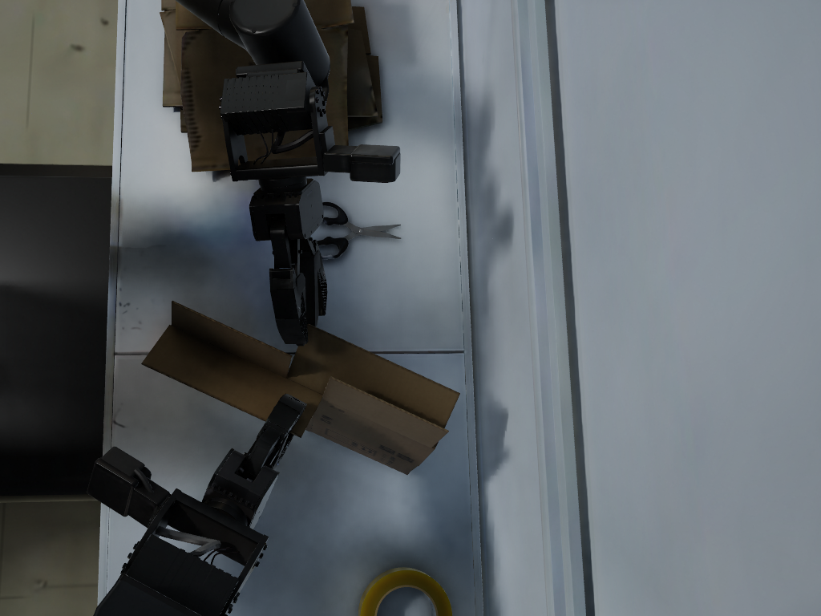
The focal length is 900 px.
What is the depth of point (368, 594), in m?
1.143
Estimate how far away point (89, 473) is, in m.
1.445
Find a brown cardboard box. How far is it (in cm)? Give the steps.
Position in the image: (402, 415)
Endpoints: (171, 319), (438, 442)
Size in pixels = √((438 - 171)² + (442 - 319)²) = 294 px
Physical size ≈ 33.1 cm
Distance from the camera = focal length × physical size / size in pixels = 900 × 33.1 / 294 = 101.3 cm
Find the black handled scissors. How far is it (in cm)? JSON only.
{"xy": [370, 233], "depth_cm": 128.1}
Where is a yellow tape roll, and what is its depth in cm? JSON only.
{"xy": [372, 606], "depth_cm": 114.1}
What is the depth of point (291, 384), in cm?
102.7
